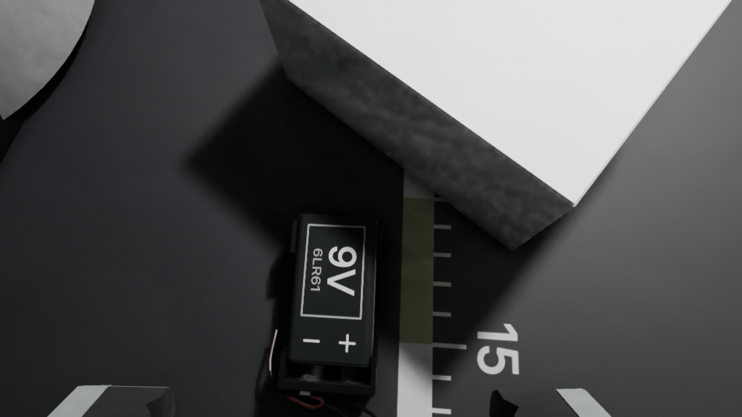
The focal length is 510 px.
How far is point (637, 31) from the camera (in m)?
0.129
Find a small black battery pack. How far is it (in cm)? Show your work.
Location: (332, 306)
Edge pixels: (322, 406), (326, 214)
Apparent size = sqrt((326 - 322)^2 + (406 - 214)^2) = 192 px
Physical size ≈ 5.7 cm
Distance = focal length * physical size / apparent size = 510 * 5.7 / 192 = 15.1 cm
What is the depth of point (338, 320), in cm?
15.5
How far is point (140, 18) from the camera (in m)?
0.218
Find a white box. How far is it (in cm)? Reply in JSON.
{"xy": [506, 61], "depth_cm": 13.0}
